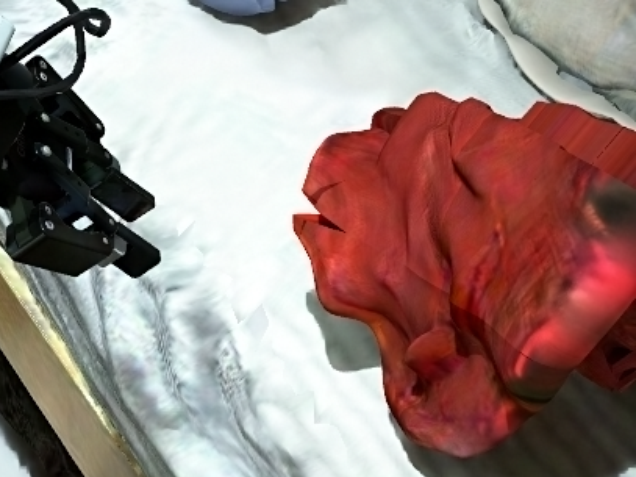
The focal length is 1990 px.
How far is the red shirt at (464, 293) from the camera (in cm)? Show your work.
True size ≈ 21.5 cm
Opposite edges: (464, 100), (464, 458)
Apparent size = 458 - 100 = 358 px
Distance from the camera = focal length × true size / apparent size = 1990 × 21.5 / 358 = 119.5 cm
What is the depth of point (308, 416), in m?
1.286
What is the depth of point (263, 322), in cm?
133.8
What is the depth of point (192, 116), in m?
1.436
